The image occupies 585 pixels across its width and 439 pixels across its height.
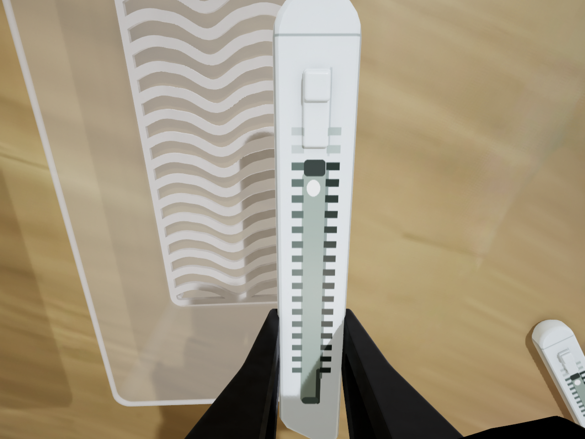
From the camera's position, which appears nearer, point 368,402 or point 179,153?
point 368,402

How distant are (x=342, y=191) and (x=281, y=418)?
0.090 meters

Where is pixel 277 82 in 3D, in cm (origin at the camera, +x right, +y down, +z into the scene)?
(-0.4, -3.6, 9.2)

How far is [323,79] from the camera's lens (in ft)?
0.290

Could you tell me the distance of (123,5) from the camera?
163 mm

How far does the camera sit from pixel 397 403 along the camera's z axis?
7.8 cm

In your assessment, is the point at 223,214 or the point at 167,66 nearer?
the point at 167,66

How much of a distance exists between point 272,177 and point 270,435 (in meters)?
0.122

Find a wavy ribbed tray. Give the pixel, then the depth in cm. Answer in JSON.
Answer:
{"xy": [138, 45], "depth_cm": 16.8}

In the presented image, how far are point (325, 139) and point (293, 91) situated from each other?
1.5 cm

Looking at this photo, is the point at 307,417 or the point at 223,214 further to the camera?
the point at 223,214

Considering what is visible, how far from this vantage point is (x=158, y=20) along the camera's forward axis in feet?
0.545

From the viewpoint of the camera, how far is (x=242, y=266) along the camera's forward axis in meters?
0.209

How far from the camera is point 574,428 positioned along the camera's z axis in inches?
0.52

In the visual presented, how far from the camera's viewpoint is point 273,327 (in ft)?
0.363

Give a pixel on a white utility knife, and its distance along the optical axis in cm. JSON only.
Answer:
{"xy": [306, 276], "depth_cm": 11.1}

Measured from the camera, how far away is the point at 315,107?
0.302ft

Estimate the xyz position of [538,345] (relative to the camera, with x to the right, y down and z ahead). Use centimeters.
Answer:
(16.1, 8.3, 23.1)
